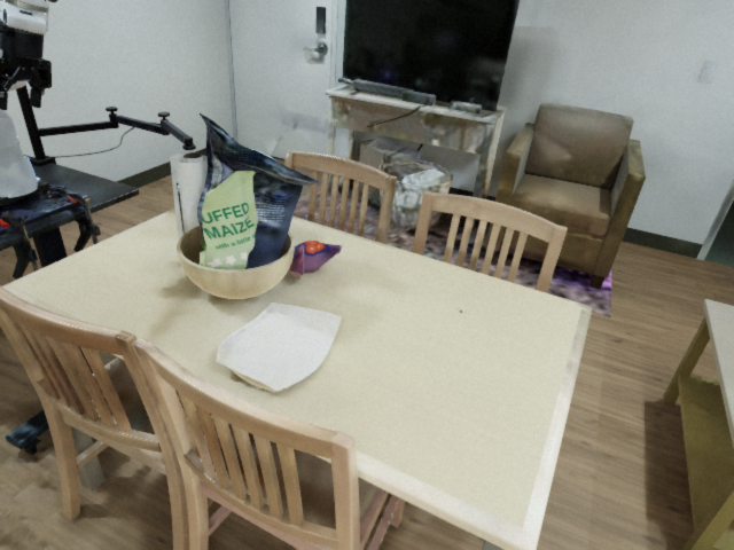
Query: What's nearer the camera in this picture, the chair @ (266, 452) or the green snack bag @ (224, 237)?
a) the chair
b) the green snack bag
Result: a
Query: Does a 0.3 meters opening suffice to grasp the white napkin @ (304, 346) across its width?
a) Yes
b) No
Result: a
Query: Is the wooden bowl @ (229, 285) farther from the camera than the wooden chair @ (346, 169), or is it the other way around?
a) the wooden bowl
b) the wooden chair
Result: b
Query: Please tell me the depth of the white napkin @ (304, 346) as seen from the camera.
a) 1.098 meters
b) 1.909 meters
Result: a
